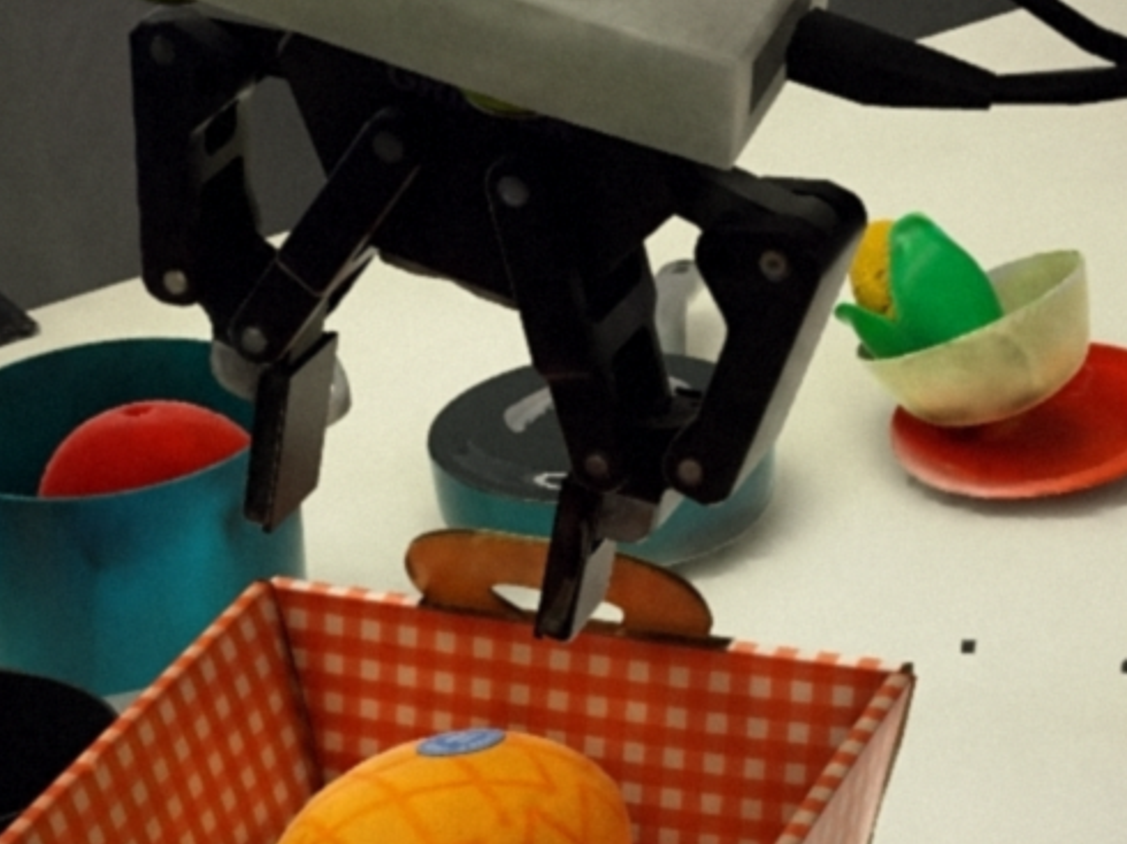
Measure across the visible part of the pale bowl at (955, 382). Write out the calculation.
Actual size: about 7.1 cm
Opposite edges: (899, 402), (1090, 292)
Size in pixels = sqrt((1090 - 899)^2 + (402 - 292)^2) = 220 px
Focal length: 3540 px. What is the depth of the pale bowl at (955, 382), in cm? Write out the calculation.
Depth = focal length * actual size / size in pixels = 3540 * 7.1 / 220 = 114.2 cm
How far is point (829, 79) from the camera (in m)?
0.525
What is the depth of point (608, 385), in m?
0.656
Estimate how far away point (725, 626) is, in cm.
108.6
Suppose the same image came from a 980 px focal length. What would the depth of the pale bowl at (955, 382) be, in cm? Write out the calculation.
Depth = focal length * actual size / size in pixels = 980 * 7.1 / 220 = 31.6 cm
